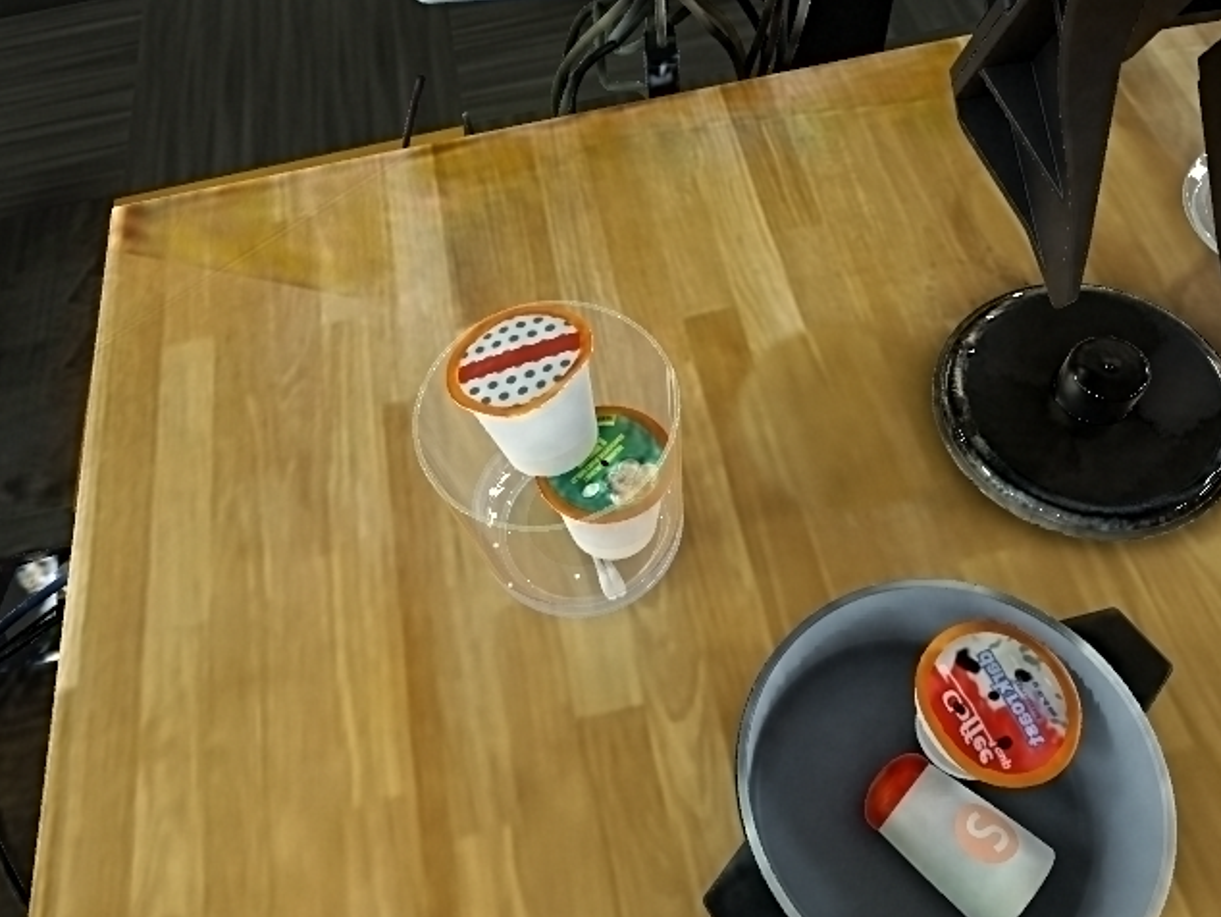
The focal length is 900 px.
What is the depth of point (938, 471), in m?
0.38
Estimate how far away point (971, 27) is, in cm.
158.3
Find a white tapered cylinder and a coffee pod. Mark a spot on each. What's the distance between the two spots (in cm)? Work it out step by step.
White tapered cylinder: at (935, 815), depth ≈ 28.6 cm
Coffee pod: at (1023, 733), depth ≈ 28.2 cm
Difference across the image ≈ 3.8 cm
Depth difference = 28.6 − 28.2 = 0.4 cm
Distance = √(difference across the image² + depth difference²) = √(3.8² + 0.4²) = 3.8 cm
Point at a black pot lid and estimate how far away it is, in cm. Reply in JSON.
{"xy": [1087, 397], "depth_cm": 35.4}
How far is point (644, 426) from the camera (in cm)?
33.1
